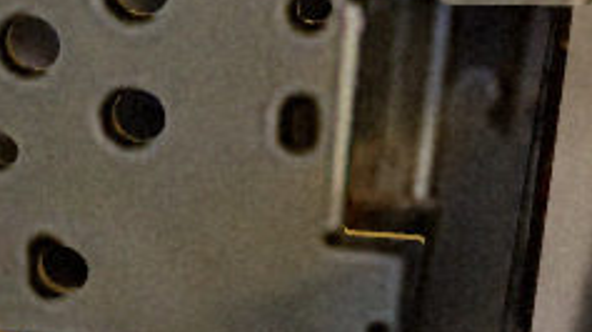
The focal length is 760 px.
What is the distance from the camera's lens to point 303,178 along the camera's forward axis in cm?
7.3

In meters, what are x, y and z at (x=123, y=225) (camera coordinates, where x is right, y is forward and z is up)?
(-0.017, 0.077, -0.006)

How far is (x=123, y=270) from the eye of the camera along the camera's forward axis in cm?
7.8

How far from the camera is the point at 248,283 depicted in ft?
0.25

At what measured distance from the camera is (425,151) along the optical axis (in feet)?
0.26

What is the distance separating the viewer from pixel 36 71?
7.3 cm

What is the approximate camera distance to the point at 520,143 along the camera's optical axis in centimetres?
7.9

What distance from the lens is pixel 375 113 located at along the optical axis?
7.9 cm

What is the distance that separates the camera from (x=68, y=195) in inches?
3.01

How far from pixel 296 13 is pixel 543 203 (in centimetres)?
10.1

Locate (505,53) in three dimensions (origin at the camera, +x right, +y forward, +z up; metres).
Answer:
(0.021, 0.076, 0.011)

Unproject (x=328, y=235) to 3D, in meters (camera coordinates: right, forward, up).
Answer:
(0.003, 0.075, -0.007)

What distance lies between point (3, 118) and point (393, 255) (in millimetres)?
40

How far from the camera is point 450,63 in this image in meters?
0.08
